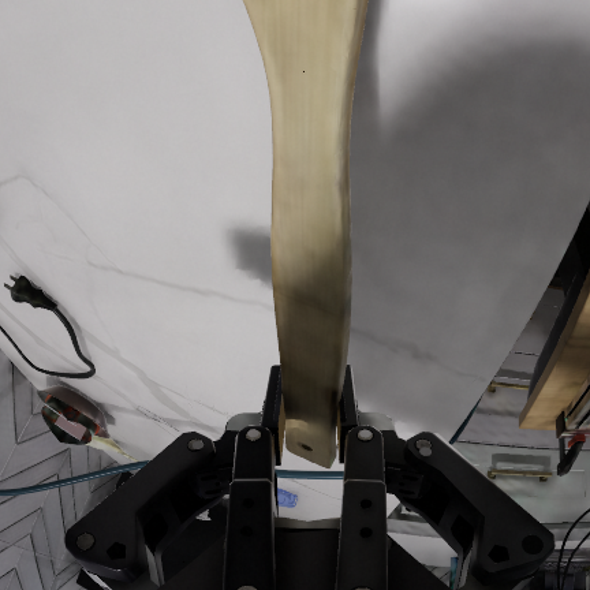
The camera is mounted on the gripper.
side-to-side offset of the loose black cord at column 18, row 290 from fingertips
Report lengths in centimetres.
left by 25.9 cm
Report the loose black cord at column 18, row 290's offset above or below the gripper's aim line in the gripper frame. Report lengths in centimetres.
down by 1.7 cm
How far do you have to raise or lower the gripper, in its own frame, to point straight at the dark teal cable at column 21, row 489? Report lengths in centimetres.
down by 26.6 cm
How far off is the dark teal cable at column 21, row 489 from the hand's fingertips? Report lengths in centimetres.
45.0 cm
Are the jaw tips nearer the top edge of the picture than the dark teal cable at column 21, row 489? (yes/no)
yes
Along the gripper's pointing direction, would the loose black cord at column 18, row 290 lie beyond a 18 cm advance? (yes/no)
no
